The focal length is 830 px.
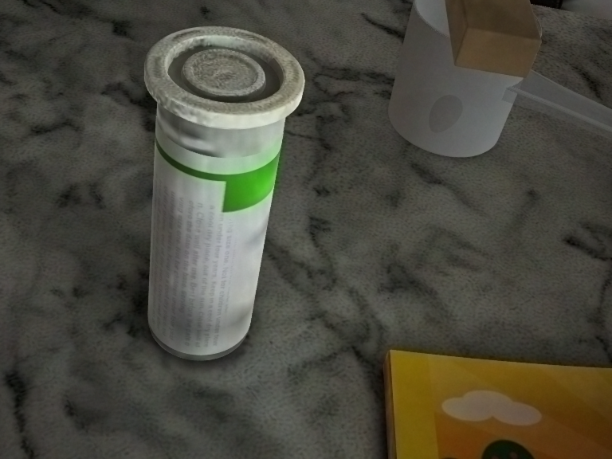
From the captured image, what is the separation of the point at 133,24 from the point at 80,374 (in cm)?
17.8

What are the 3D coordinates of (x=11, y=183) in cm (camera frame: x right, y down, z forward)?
(-9.4, -1.5, 26.5)

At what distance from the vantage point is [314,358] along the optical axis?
23.3 centimetres

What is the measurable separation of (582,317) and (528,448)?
65 mm

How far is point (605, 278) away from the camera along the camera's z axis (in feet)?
0.903

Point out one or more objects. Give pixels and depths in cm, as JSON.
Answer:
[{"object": "small white capped bottle", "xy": [202, 301], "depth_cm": 20.7}]

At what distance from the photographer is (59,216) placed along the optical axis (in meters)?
0.258

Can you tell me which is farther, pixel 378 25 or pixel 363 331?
pixel 378 25

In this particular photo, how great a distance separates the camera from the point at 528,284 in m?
0.267

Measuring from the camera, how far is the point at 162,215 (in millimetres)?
194

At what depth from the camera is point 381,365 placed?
23.5 cm

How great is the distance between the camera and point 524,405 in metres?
0.220

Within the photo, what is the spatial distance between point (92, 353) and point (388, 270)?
9.5 cm

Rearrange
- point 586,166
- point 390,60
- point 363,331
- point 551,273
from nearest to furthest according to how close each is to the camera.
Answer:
point 363,331 → point 551,273 → point 586,166 → point 390,60

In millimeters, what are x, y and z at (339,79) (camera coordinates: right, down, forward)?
(14, -61, 338)

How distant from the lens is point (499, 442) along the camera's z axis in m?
0.210

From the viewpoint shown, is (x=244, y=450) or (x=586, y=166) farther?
(x=586, y=166)

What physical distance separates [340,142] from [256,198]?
12.4cm
